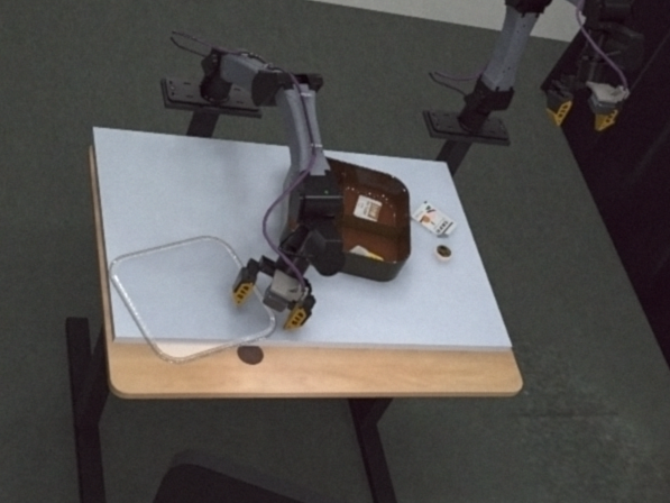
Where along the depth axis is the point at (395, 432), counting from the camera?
roughly 9.5 ft
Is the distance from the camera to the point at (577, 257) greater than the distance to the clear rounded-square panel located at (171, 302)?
yep
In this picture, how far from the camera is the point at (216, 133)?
roughly 11.1 ft
